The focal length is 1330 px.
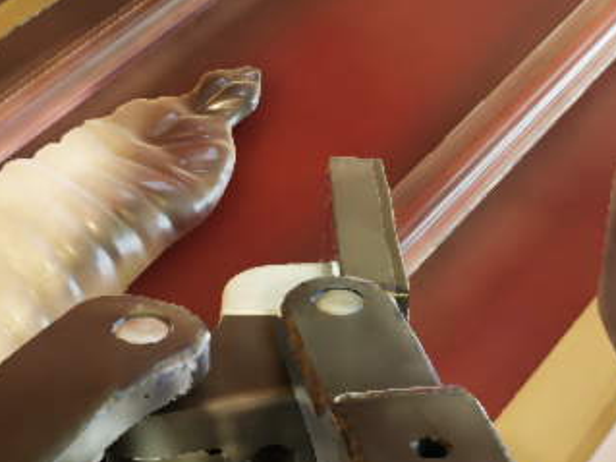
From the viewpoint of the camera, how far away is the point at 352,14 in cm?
35.8

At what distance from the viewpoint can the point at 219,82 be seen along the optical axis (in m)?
0.327

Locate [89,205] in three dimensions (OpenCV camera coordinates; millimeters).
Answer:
(-47, -5, 284)

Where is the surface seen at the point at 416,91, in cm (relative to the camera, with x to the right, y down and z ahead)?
(2.7, -3.5, 33.3)

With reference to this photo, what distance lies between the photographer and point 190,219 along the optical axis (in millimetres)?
299

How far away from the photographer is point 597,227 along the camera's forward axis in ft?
0.965

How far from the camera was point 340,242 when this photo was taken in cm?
14.2

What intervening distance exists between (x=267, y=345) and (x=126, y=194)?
0.549 feet

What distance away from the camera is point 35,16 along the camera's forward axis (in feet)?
1.214

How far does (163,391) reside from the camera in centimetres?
11.5

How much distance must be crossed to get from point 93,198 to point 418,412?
195 mm

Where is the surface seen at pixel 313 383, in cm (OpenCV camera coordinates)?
(0.0, 1.3, 11.3)

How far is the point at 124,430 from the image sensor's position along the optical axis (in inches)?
4.42

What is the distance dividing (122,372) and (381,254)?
0.038 m

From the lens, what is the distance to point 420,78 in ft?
1.104
